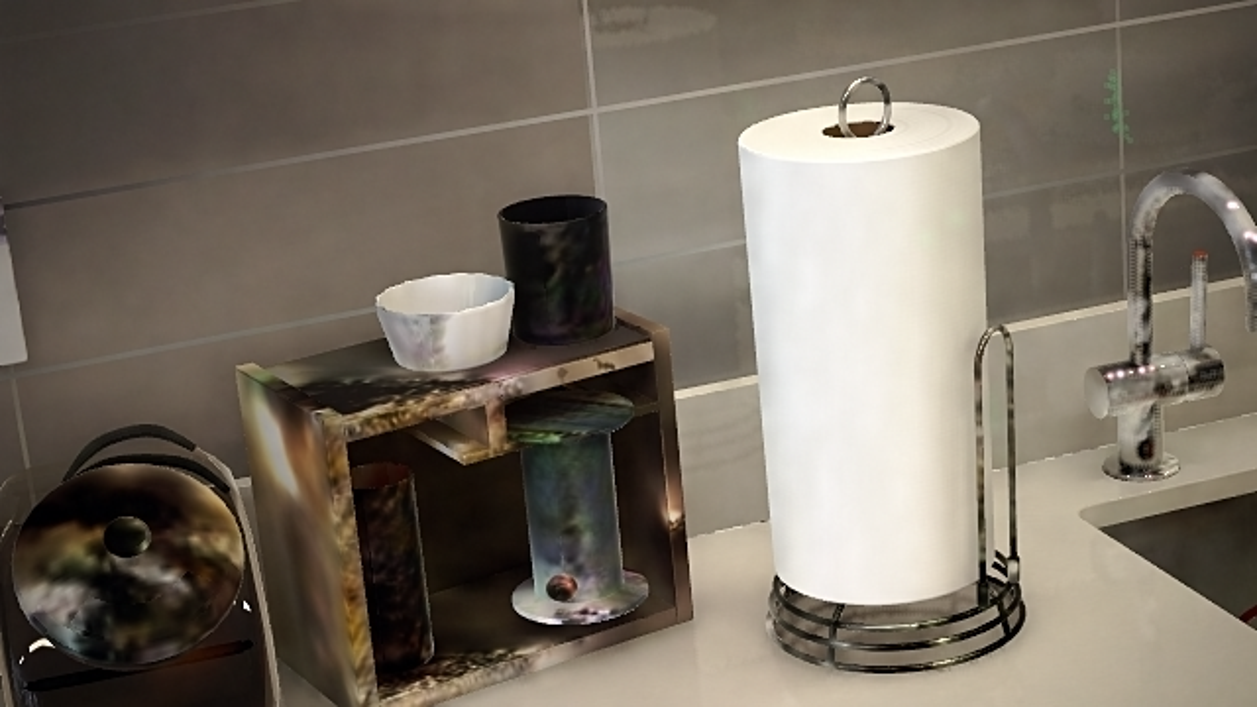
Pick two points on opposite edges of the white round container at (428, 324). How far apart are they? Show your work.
Actual span ≈ 7.8 cm
Endpoints: (383, 329), (510, 316)
Span in the image = √((510 − 383)² + (329 − 316)²) = 128 px
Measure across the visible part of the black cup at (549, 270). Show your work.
Actual span ≈ 6.5 cm
Endpoints: (506, 276), (610, 263)
Span in the image = √((610 − 506)² + (276 − 263)²) = 105 px
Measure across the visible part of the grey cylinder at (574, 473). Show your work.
Actual span ≈ 14.7 cm
Endpoints: (571, 391), (581, 624)
Span in the image = √((581 − 571)² + (624 − 391)²) = 233 px
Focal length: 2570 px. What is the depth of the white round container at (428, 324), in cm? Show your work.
Depth = focal length × actual span ÷ span in the image = 2570 × 7.8 ÷ 128 = 156.6 cm
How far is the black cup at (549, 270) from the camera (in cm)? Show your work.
Depth = focal length × actual span ÷ span in the image = 2570 × 6.5 ÷ 105 = 159.1 cm
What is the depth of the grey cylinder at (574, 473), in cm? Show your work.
Depth = focal length × actual span ÷ span in the image = 2570 × 14.7 ÷ 233 = 162.1 cm
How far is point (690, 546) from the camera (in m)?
1.780
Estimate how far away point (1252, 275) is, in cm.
166.7
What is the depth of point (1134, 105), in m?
1.845
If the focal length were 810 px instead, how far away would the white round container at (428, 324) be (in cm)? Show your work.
Depth = focal length × actual span ÷ span in the image = 810 × 7.8 ÷ 128 = 49.4 cm
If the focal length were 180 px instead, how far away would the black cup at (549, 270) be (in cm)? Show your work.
Depth = focal length × actual span ÷ span in the image = 180 × 6.5 ÷ 105 = 11.1 cm
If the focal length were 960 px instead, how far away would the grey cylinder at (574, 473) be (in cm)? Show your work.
Depth = focal length × actual span ÷ span in the image = 960 × 14.7 ÷ 233 = 60.6 cm
